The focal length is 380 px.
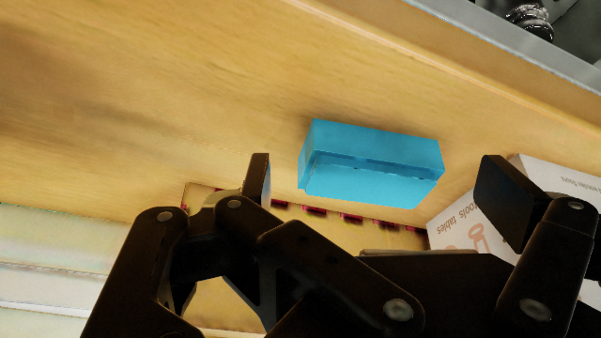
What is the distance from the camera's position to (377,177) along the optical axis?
176mm

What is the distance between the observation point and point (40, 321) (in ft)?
0.77

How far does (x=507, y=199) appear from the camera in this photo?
13.5 centimetres

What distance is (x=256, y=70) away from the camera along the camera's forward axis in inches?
6.23

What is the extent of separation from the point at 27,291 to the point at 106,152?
0.11 metres

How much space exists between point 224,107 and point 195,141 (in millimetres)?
30

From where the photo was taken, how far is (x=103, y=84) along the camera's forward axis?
0.543 ft

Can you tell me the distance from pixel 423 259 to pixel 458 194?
15.2 cm

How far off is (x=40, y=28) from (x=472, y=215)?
222mm

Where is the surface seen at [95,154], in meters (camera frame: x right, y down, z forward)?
(-0.109, -0.008, 0.204)

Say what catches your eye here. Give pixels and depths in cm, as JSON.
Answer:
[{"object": "blue rectangular block", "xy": [362, 149], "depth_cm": 17.4}]

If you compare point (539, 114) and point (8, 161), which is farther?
point (8, 161)

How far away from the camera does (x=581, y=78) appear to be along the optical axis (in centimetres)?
21.5

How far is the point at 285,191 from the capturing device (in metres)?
0.23

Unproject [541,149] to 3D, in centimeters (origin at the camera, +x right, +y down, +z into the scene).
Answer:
(12.3, -1.0, 19.6)

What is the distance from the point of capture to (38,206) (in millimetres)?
248

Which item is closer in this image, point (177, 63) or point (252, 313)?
point (177, 63)

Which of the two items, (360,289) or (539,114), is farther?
(539,114)
